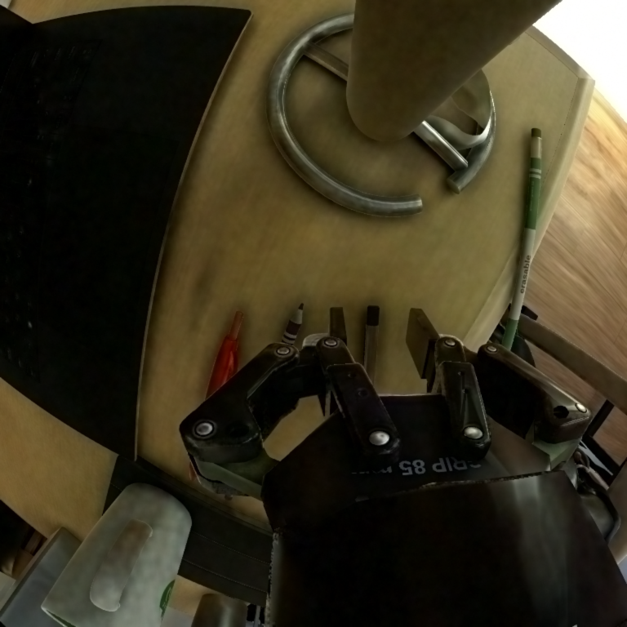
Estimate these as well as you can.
In terms of distance to the camera, which is greater: the white mug at (148, 522) or the paper towel holder at (309, 168)?
A) the paper towel holder
B) the white mug
B
Please report the distance between the lens and the spot at (593, 153).
A) 21.1 cm
B) 40.5 cm
C) 11.0 cm
D) 77.8 cm
D
From the camera's point of view, which is nearer: the pen at (367, 357) or the long tube at (424, 55)?
A) the pen
B) the long tube
B
Tell me how far into the scene the spot at (381, 74) sits, measured from the camera.
A) 4.1 cm
B) 8.4 cm
B
Between the pen at (367, 357) and the chair at (590, 367), what's the distance?
A) 31.7 cm
B) 19.8 cm
A
Looking at this photo, would you say the spot at (132, 4) is nearer to the camera than the chair at (590, 367)?
A) No
B) Yes
B
